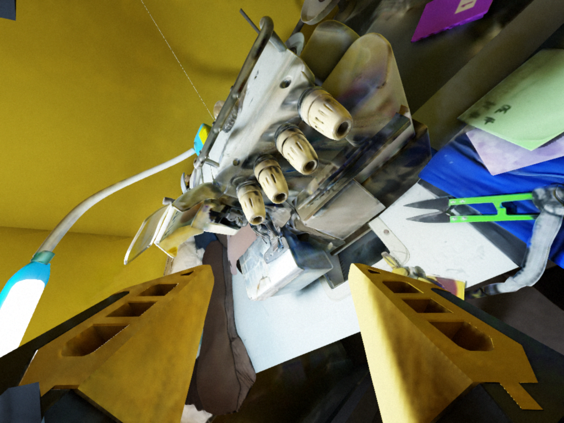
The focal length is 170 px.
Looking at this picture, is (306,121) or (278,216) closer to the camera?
(306,121)

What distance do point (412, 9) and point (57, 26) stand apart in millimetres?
574

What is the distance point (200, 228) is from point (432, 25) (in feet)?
1.32

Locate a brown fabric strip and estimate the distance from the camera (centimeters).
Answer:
(222, 390), 32.0 centimeters

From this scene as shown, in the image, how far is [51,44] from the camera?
28.3 cm

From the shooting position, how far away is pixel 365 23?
31.4cm

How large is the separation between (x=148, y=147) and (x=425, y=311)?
601mm

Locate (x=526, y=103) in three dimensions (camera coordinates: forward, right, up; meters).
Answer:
(0.148, 0.220, 0.097)

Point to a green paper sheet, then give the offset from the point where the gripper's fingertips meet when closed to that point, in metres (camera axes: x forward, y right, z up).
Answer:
(540, 87), offset (0.050, 0.228, 0.142)

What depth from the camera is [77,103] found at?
13.50 inches

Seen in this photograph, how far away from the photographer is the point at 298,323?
0.935ft

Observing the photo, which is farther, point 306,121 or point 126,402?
point 306,121

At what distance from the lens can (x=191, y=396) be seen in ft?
1.11

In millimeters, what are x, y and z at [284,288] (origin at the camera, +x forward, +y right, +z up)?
(243, 4, -114)

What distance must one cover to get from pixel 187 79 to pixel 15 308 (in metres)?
0.45

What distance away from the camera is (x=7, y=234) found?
45.3 centimetres

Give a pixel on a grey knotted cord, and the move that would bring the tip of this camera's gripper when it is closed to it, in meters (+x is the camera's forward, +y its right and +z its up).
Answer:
(553, 220), offset (0.031, 0.208, 0.026)

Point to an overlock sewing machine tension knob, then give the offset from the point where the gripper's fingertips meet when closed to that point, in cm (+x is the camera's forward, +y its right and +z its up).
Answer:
(254, 200), offset (4.0, -2.2, 4.2)

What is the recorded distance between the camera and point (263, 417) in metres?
0.50

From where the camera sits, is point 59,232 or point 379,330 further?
point 59,232

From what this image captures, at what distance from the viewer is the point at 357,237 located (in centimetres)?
30.4

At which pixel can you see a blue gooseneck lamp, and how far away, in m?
[26,281], 0.127 m
